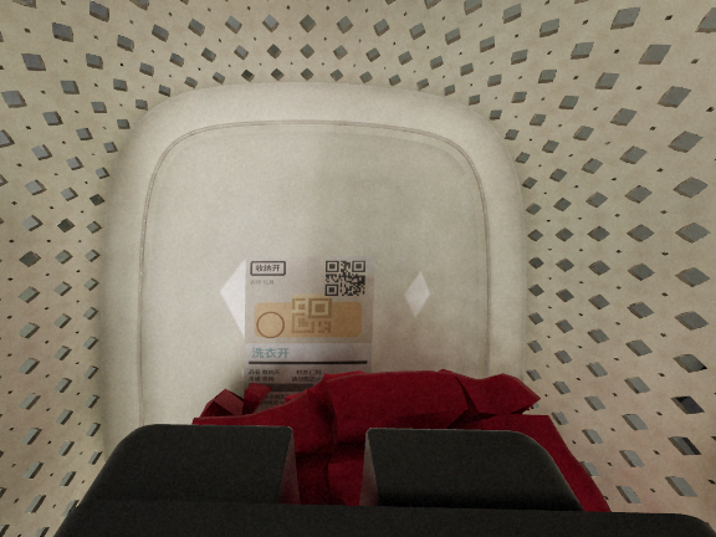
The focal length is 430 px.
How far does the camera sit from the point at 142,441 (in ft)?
0.150

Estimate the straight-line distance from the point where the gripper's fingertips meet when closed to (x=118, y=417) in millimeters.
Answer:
109

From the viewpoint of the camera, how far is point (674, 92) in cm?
32.8

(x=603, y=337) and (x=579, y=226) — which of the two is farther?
(x=603, y=337)

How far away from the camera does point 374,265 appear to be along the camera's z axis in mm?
195

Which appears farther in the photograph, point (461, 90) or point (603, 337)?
point (603, 337)

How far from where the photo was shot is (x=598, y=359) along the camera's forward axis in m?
0.168

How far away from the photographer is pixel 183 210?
0.186 metres

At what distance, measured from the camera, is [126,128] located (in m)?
0.174

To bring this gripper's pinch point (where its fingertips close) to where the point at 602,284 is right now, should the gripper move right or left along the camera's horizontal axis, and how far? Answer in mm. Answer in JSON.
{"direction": "right", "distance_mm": 98}

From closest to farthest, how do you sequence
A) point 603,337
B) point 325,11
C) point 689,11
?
point 689,11, point 325,11, point 603,337

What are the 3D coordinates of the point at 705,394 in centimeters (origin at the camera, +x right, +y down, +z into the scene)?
(9.8, 3.6, 13.2)

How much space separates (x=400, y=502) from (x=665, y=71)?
0.462ft

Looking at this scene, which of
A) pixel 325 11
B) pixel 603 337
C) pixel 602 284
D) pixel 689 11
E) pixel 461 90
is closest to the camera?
pixel 689 11

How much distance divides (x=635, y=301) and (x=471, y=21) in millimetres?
107

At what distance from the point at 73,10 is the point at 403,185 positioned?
135mm

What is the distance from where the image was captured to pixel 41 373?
148 mm

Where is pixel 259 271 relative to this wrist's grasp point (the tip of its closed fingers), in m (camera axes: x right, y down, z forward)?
(-0.035, -0.080, 0.042)

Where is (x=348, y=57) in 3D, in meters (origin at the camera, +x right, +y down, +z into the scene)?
(-0.004, -0.082, 0.168)

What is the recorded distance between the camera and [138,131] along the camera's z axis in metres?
0.179

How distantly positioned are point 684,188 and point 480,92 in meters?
0.234

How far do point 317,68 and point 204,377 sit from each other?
14.2 centimetres

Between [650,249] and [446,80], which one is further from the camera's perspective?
[446,80]

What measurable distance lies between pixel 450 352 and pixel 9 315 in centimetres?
17.6

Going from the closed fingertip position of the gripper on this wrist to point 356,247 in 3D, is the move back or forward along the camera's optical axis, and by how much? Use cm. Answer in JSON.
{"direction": "forward", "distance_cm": 4.8}

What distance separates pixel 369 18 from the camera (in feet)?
0.474

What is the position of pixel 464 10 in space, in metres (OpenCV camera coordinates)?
(0.033, -0.081, 0.140)
